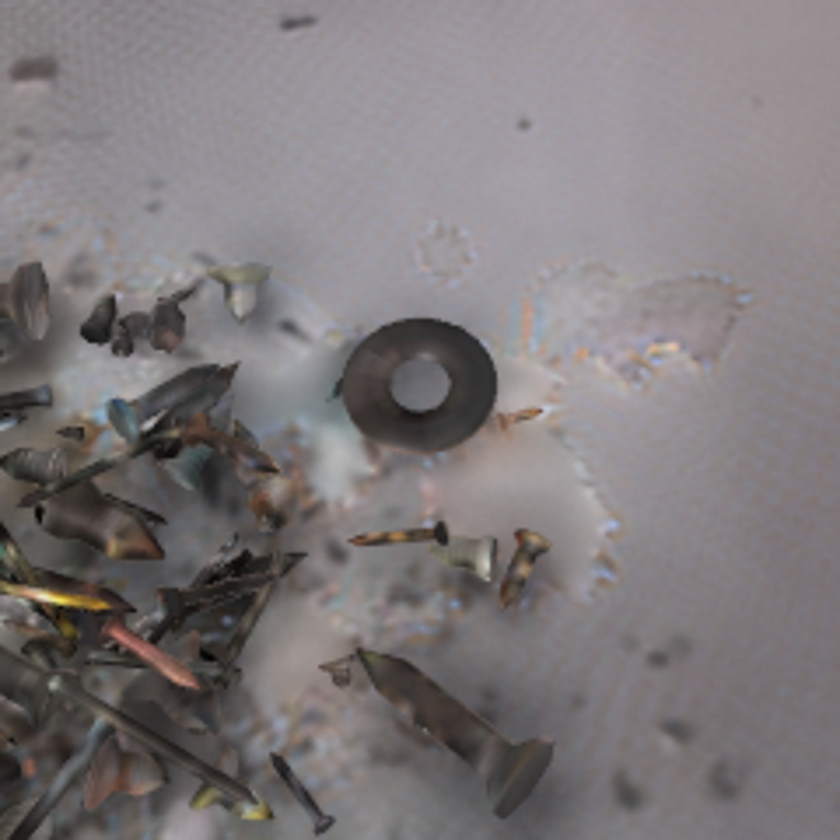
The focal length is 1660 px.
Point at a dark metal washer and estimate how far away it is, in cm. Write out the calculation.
Location: (372, 411)
Opposite edges: (343, 386), (496, 386)
Span in the image = 496 − 343 = 153 px
Real span ≈ 2.0 cm
Distance = focal length × real span ÷ span in the image = 1660 × 2.0 ÷ 153 = 21.7 cm
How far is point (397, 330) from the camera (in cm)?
22.3
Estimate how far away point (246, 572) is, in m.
0.20
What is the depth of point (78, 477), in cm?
20.2
